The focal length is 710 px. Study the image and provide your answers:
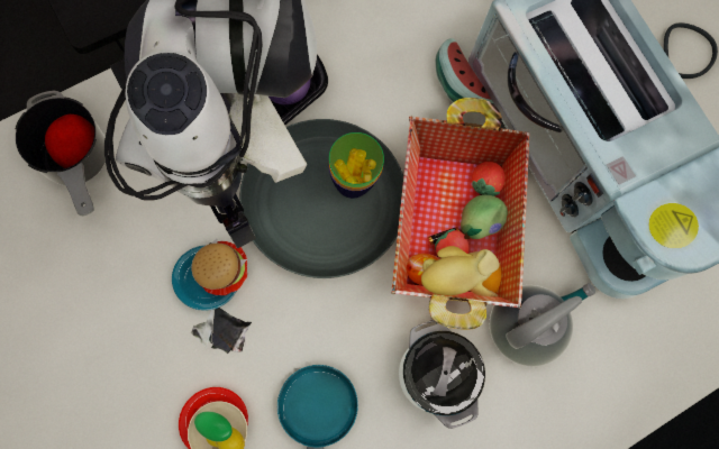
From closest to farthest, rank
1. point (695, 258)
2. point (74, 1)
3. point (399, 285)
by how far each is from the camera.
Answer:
point (695, 258) → point (399, 285) → point (74, 1)

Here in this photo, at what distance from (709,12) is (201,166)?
97.9 centimetres

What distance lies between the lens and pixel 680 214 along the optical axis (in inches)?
35.47

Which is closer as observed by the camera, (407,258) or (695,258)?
(695,258)

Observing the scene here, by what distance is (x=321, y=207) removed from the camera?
42.88 inches

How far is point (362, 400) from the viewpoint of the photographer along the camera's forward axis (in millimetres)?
1024

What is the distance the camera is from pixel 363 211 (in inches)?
42.96

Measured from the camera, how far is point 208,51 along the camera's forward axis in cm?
67.1

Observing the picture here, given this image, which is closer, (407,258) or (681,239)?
(681,239)

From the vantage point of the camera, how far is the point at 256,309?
1.05 meters

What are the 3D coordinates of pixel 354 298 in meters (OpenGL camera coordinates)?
(-0.008, -0.110, -1.062)

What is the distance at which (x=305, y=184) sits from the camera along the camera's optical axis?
1097 millimetres

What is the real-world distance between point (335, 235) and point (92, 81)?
462 millimetres

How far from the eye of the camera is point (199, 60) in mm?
675

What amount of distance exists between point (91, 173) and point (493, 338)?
649 mm

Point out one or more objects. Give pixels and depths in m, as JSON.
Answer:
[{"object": "green cup", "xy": [339, 147], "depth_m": 1.020}, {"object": "grey curved handle", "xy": [519, 336], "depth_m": 0.958}, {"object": "toy hamburger", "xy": [226, 276], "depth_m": 0.991}]

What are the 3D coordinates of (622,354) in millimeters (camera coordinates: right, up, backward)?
(396, -195, -1062)

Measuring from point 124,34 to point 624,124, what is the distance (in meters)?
0.78
